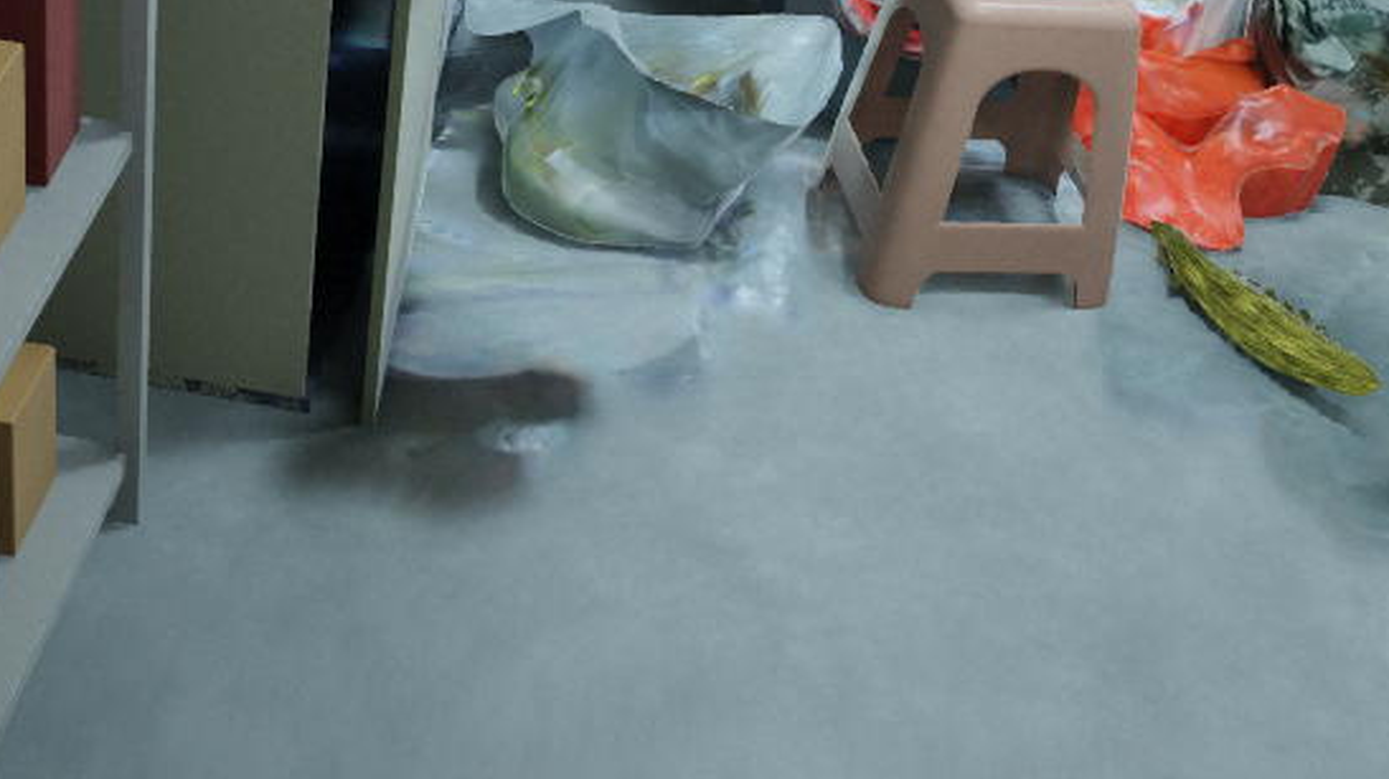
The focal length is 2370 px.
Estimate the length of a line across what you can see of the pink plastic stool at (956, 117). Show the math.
True size ≈ 45.5 cm
Edges: (840, 108), (1131, 132)
Apparent size = √((1131 - 840)² + (132 - 108)²) = 292 px
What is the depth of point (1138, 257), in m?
3.685
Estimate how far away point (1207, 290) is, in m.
3.537
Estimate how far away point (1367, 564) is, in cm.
313.5
